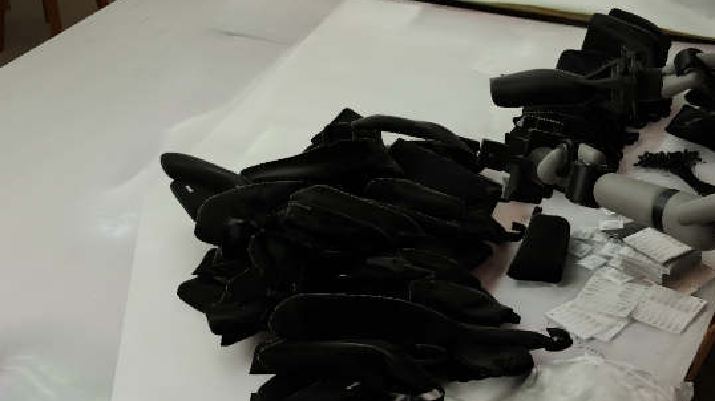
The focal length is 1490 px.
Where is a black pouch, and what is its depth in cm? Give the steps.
Position in the image: (457, 304)
Endpoints: (410, 286), (508, 319)
Size in pixels = √((508 − 410)² + (319 − 286)²) = 103 px
Physical size ≈ 15.4 cm
Depth = focal length × physical size / size in pixels = 1490 × 15.4 / 103 = 222.8 cm
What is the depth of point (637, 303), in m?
2.329
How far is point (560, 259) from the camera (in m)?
2.397
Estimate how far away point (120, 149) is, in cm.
288.9
